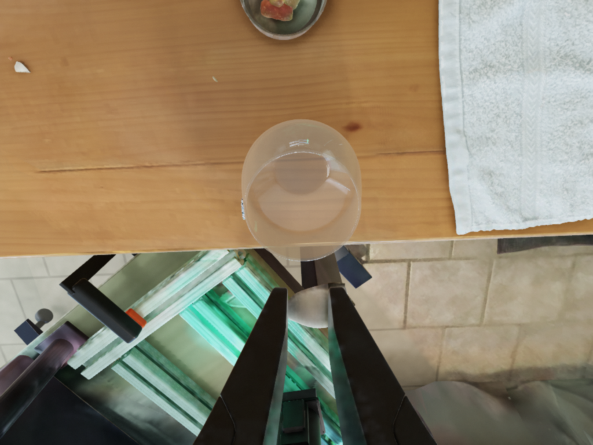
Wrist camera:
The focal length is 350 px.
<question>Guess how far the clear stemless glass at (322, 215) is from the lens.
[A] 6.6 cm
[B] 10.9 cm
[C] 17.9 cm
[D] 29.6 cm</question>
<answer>D</answer>
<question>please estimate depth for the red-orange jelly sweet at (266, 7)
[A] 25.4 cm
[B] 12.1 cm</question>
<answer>A</answer>
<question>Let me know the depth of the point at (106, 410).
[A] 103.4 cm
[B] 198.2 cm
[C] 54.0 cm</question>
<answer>C</answer>
